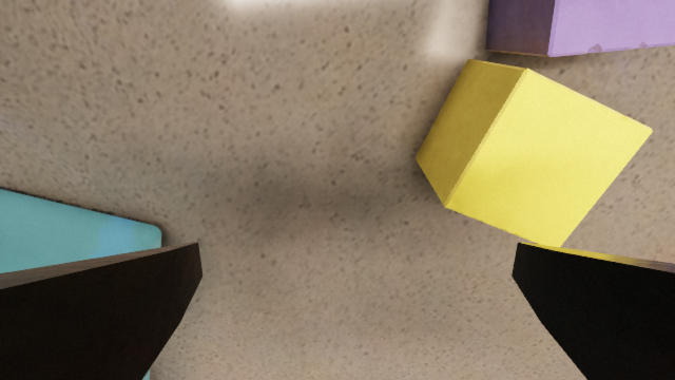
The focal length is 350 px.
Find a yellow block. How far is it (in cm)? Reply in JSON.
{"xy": [556, 135], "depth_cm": 12.4}
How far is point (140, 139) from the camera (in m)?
0.189
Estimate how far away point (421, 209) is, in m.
0.204
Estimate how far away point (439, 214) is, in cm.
20.6
